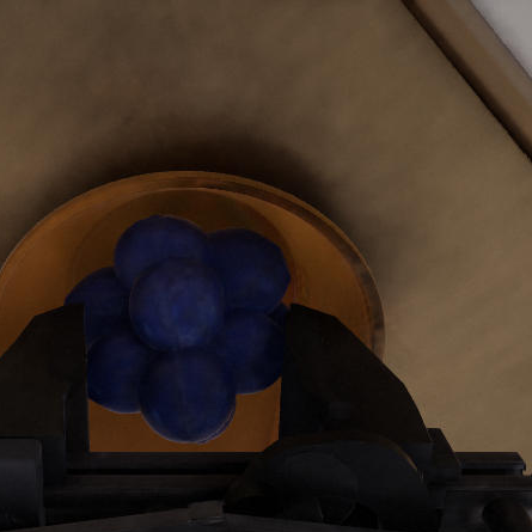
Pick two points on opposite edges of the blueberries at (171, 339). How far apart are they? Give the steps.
True size ≈ 3.9 cm
Opposite edges: (155, 432), (193, 222)
Size in the image = √((193 - 155)² + (432 - 222)²) = 213 px
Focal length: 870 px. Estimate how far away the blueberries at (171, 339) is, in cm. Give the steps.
Distance = focal length · true size / size in the image = 870 · 3.9 / 213 = 15.9 cm
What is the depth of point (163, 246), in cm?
15.6
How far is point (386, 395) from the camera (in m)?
0.13
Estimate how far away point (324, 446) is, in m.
0.11
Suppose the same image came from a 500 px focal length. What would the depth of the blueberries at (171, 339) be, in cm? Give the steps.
Distance = focal length · true size / size in the image = 500 · 3.9 / 213 = 9.2 cm
